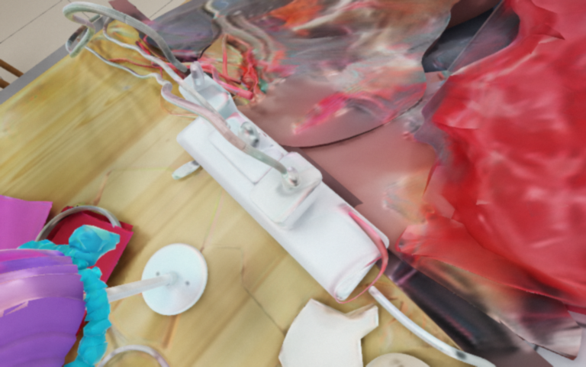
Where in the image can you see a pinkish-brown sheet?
(364, 162)

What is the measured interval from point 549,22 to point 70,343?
12.66 inches

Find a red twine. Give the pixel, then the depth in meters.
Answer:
(245,95), 0.211 meters

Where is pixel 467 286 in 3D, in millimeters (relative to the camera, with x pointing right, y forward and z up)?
(146, 185, -86)

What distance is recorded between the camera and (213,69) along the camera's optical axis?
233mm

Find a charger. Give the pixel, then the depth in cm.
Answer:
(277, 196), 14.1 cm

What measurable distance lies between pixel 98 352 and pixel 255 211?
12.2 cm

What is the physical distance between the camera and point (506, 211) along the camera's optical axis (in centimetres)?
15.5

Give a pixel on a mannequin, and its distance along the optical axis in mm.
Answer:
(46, 295), 75 mm

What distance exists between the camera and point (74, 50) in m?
0.199

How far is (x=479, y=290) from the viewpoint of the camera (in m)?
0.184

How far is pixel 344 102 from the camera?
229 millimetres

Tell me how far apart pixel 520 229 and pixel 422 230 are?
61 mm

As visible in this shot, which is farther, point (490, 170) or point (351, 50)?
point (351, 50)

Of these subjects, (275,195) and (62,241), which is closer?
(275,195)

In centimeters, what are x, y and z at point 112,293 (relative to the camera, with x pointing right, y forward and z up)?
(-11.2, 13.7, -6.8)

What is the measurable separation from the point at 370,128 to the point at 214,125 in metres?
0.176

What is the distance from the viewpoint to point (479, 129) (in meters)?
0.168

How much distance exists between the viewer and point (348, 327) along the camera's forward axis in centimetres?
18.2

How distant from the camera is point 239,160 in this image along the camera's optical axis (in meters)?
0.150

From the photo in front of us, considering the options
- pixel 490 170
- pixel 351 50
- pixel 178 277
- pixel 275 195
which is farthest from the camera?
pixel 351 50
